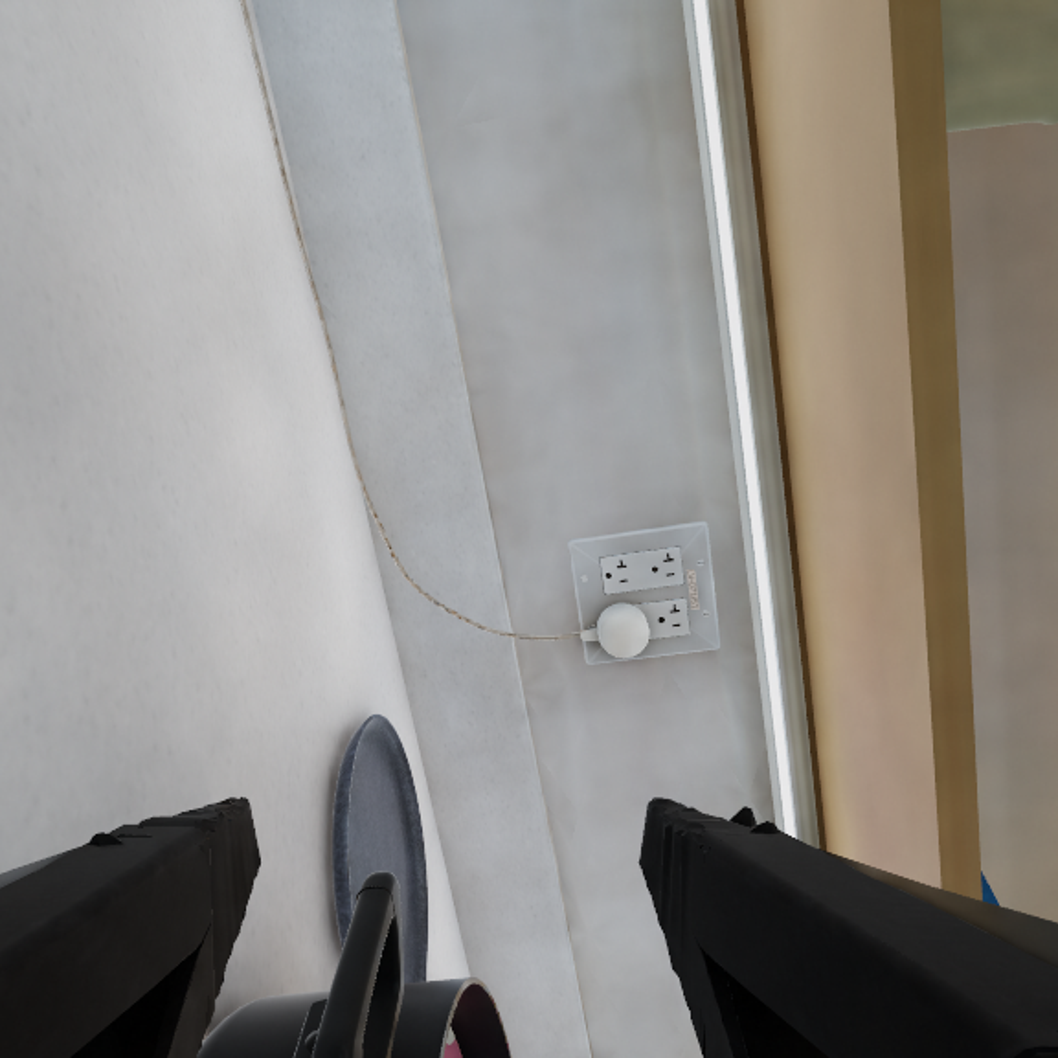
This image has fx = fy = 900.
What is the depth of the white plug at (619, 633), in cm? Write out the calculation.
True span ≈ 4.5 cm
Opposite edges: (600, 613), (638, 653)
Span in the image = √((638 - 600)² + (653 - 613)²) = 55 px
Depth = focal length · true span / span in the image = 900 · 4.5 / 55 = 73.6 cm
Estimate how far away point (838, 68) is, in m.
0.42
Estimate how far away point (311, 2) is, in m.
0.66
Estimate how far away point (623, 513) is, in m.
0.75
